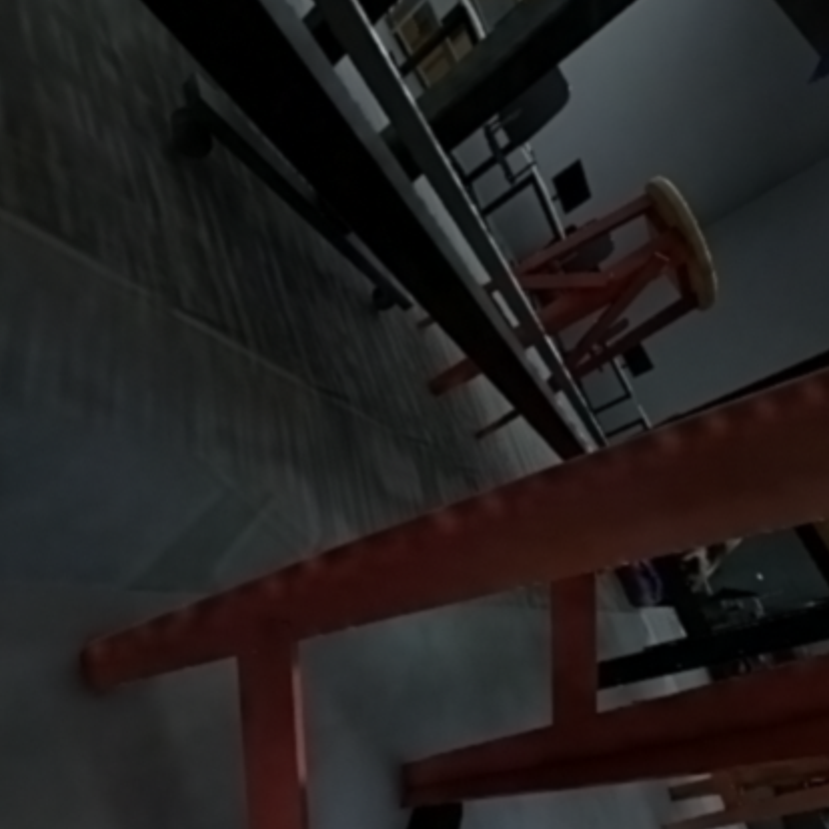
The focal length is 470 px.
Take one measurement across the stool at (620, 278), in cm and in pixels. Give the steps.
Physical span ≈ 32.3 cm
Edge pixels: (590, 224), (652, 334)
Apparent span = √((652 - 590)² + (334 - 224)²) = 126 px
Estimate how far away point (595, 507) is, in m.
0.196
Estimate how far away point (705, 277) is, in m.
1.055
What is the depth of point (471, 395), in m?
1.639
